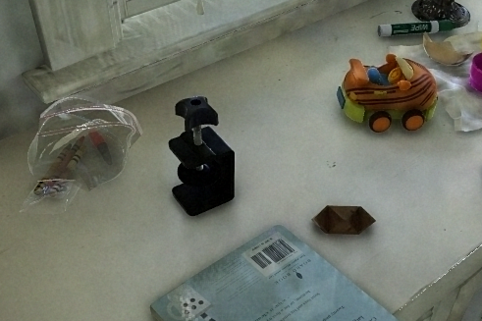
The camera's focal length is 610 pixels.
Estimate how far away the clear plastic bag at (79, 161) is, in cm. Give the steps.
Actual span ~ 9.2 cm
Edges: (30, 145), (117, 175)
Apparent span = sqrt((117 - 30)**2 + (175 - 145)**2) = 92 px
Distance from the camera = focal length * actual span / apparent span = 610 * 9.2 / 92 = 61.0 cm
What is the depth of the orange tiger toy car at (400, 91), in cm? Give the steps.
Actual span ~ 12.2 cm
Edges: (336, 95), (436, 90)
Apparent span = sqrt((436 - 336)**2 + (95 - 90)**2) = 100 px
Distance from the camera = focal length * actual span / apparent span = 610 * 12.2 / 100 = 74.4 cm
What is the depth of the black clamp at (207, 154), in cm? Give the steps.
Actual span ~ 5.8 cm
Edges: (176, 157), (234, 153)
Apparent span = sqrt((234 - 176)**2 + (157 - 153)**2) = 58 px
Distance from the camera = focal length * actual span / apparent span = 610 * 5.8 / 58 = 61.0 cm
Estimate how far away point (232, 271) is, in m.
0.578
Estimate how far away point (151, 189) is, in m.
0.670
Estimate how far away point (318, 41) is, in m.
0.899
